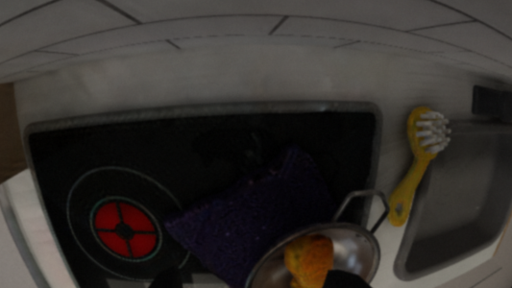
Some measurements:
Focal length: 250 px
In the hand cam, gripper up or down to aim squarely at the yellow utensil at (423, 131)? up
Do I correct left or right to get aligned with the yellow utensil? right
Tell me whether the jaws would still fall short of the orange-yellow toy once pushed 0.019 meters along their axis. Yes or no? yes
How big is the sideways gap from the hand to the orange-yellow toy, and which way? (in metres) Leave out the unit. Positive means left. -0.028
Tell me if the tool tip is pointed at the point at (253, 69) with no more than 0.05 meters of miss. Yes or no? no
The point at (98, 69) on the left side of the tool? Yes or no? yes
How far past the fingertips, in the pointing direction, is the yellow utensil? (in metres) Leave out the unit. 0.079
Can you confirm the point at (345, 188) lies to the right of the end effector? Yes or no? yes
